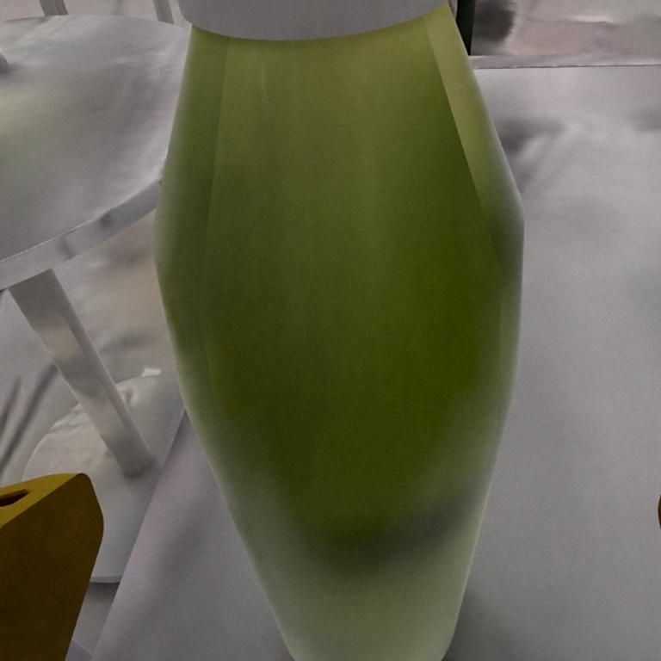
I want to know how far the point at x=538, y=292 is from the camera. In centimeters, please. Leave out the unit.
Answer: 31.6
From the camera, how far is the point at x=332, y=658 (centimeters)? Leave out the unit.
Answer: 15.6
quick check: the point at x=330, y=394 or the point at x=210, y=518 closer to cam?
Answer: point at x=330, y=394
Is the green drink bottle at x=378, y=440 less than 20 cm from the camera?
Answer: yep
